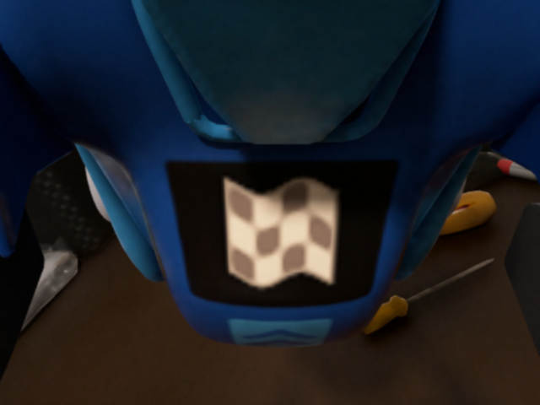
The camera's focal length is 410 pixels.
**Question:** For the small yellow screwdriver near [389, 307], what's the left/right correction for the gripper, in cm?
**Answer:** right 8.5

**Question:** In the left-right direction, how far is the spot at [365, 399] from the fingers, in cm?
**Answer:** right 5.9

**Question:** I'm aiming for the spot at [531, 398]: left or right from here?
**Answer:** right

**Question:** Would the gripper have to move left or right to meet the spot at [129, 304]?
**Answer:** left

**Question:** How far is the small yellow screwdriver near [389, 307] from where the picture was taken, in cm?
**Answer:** 29.2

